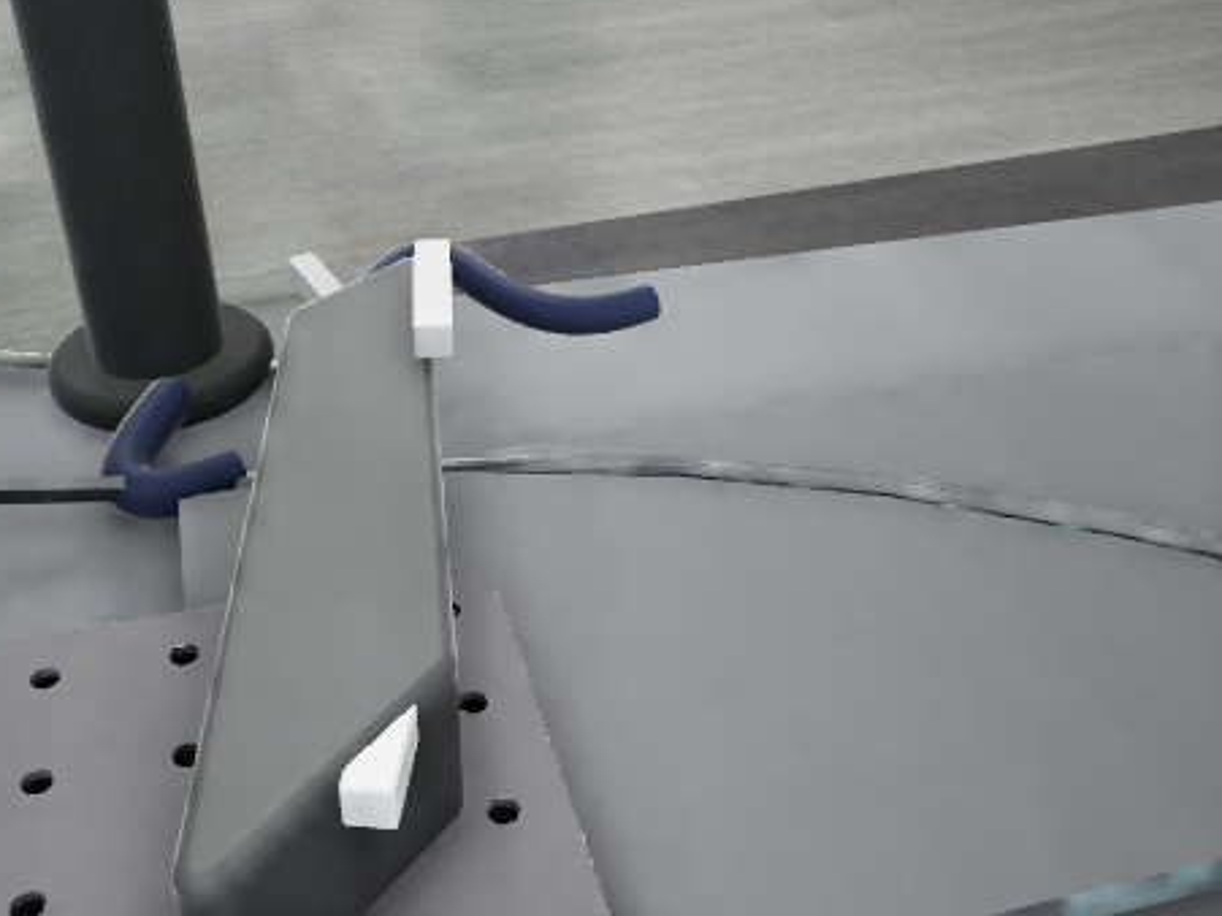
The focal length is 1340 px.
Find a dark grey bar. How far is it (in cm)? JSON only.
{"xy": [356, 808], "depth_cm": 18.7}
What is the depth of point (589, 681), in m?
0.26
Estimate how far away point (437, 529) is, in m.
0.23
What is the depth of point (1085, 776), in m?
0.23
